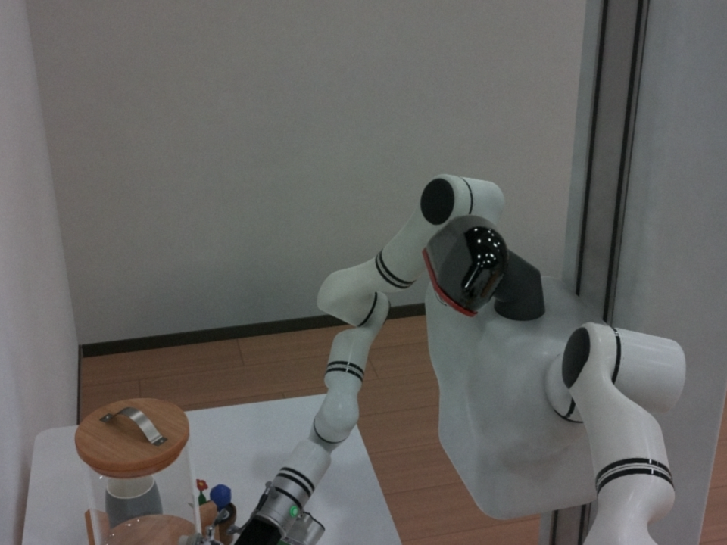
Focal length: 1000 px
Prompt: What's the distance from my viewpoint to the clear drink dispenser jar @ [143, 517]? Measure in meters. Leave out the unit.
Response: 1.32

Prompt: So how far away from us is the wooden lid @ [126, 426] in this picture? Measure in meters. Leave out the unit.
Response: 1.35

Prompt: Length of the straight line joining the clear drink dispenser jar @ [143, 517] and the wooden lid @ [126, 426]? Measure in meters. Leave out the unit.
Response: 0.12

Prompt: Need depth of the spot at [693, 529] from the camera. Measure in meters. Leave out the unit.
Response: 1.40

